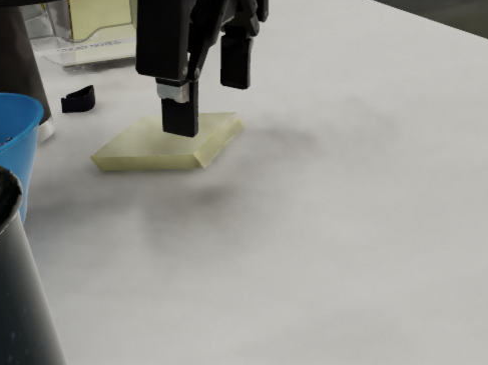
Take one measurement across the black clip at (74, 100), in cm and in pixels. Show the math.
Actual size ≈ 2.9 cm
Edges: (61, 102), (95, 97)
Size in the image = sqrt((95 - 61)^2 + (102 - 97)^2) = 34 px
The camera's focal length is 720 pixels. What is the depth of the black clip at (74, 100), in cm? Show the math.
Depth = focal length * actual size / size in the image = 720 * 2.9 / 34 = 61.4 cm
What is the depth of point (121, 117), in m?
0.595
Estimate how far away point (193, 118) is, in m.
0.439
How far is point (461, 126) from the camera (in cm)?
46.5
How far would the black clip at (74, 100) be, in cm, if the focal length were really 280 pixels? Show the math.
Depth = focal length * actual size / size in the image = 280 * 2.9 / 34 = 23.9 cm
